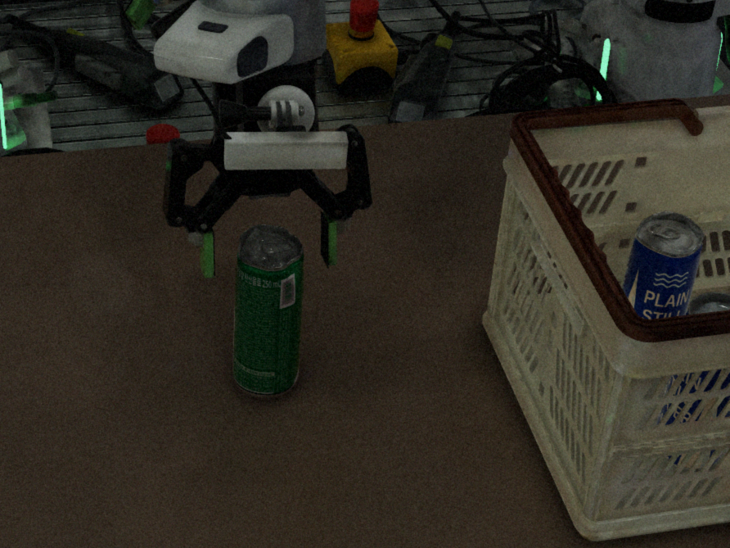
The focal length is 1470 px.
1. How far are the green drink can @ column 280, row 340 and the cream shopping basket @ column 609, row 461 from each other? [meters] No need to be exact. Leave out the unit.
0.26
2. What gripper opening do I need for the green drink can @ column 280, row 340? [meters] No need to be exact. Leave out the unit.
0.05
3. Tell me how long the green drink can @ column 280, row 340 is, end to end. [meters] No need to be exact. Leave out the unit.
0.14
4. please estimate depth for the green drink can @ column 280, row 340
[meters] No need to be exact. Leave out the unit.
1.12
